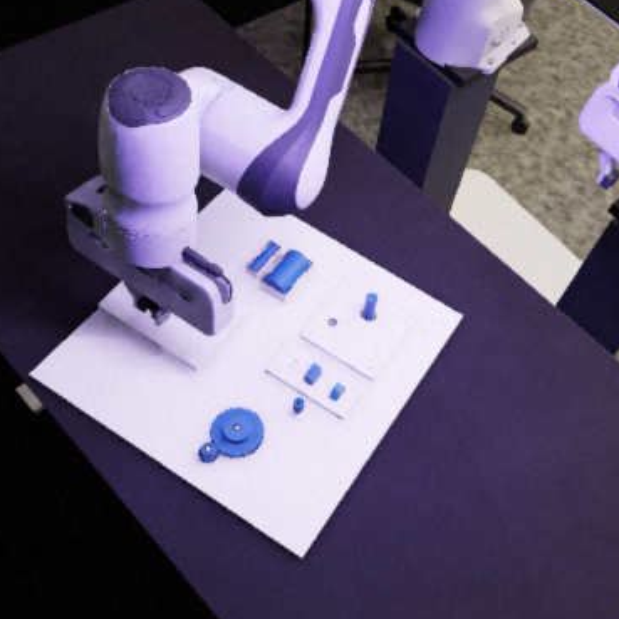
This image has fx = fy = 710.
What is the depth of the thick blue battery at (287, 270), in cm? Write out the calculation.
Physical size: about 6.1 cm
Edge pixels: (273, 287), (303, 254)
Size in pixels = sqrt((303 - 273)^2 + (287 - 254)^2) = 45 px
Depth = focal length * physical size / size in pixels = 710 * 6.1 / 45 = 96.2 cm
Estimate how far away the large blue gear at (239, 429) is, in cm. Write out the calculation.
Physical size: about 6.2 cm
Edge pixels: (218, 451), (256, 413)
Size in pixels = sqrt((256 - 218)^2 + (451 - 413)^2) = 54 px
Depth = focal length * physical size / size in pixels = 710 * 6.2 / 54 = 81.5 cm
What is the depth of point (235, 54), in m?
1.171
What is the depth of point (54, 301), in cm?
88.9
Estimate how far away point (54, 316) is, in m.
0.878
